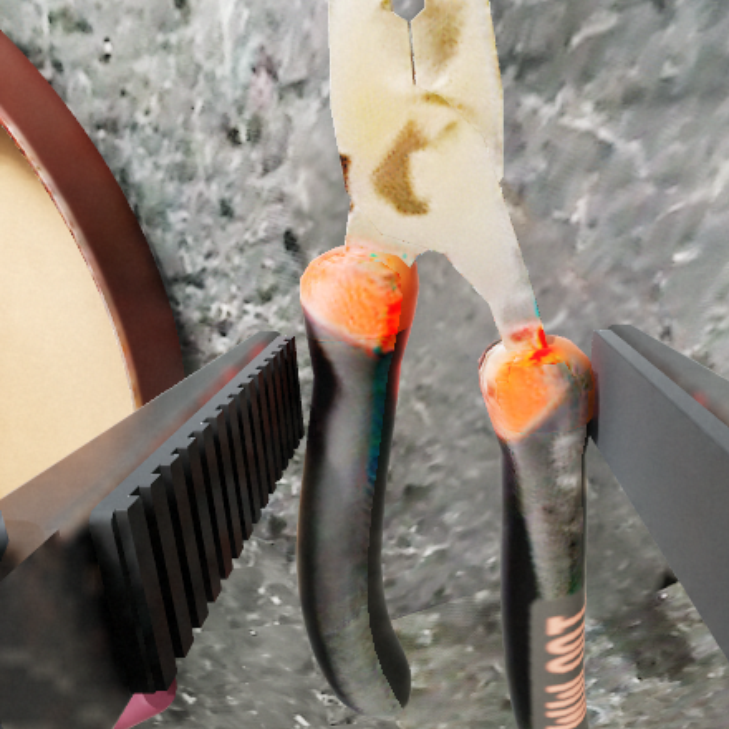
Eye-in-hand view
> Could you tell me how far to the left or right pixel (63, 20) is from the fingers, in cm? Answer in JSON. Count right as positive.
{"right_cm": -9.2}
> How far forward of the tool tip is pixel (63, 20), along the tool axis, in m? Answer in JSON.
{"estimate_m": 0.048}
